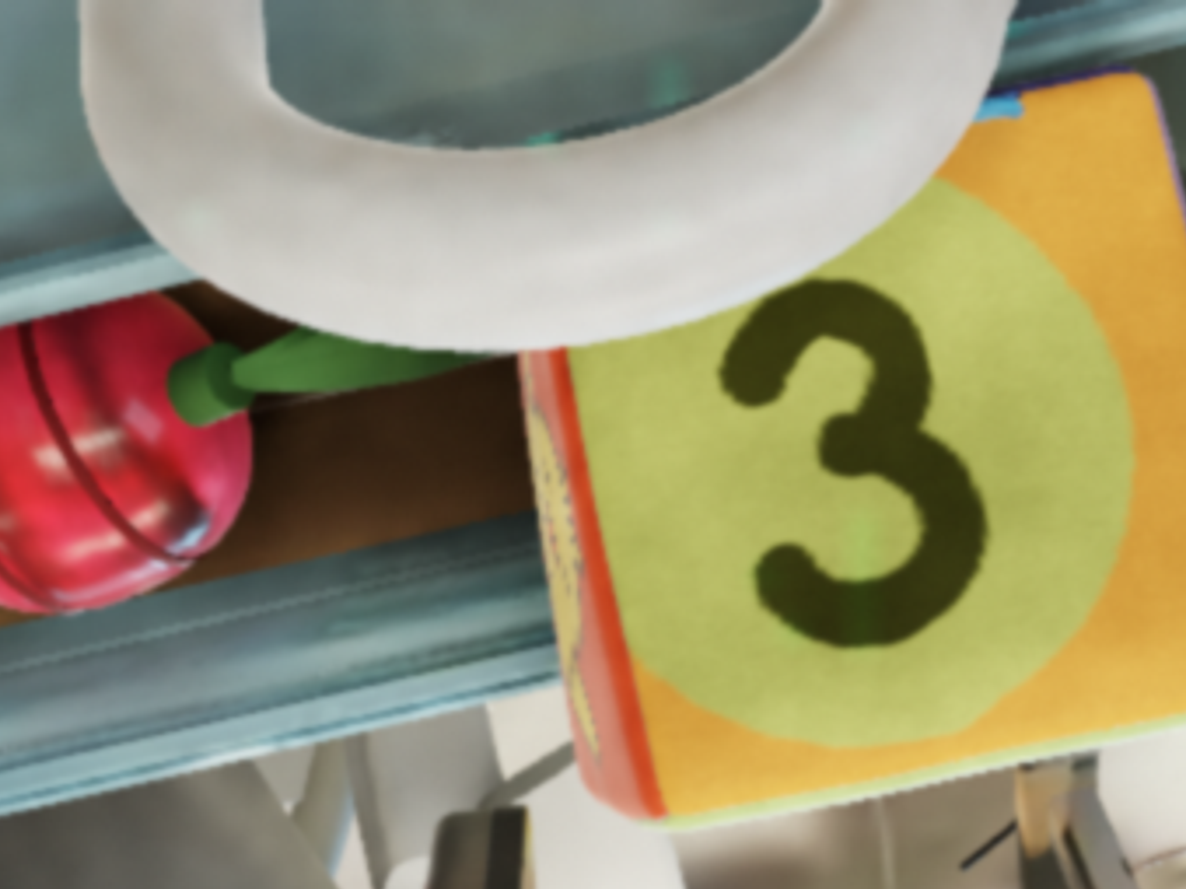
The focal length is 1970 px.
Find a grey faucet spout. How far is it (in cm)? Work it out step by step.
Position in the image: (851, 166)
Endpoints: (111, 175), (929, 175)
Size in the image = 929 - 111 = 818 px
Actual size ≈ 8.1 cm
Distance from the camera = focal length * actual size / size in the image = 1970 * 8.1 / 818 = 19.5 cm
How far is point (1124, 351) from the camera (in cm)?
22.2
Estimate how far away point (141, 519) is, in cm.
27.3
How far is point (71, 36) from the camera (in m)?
0.280
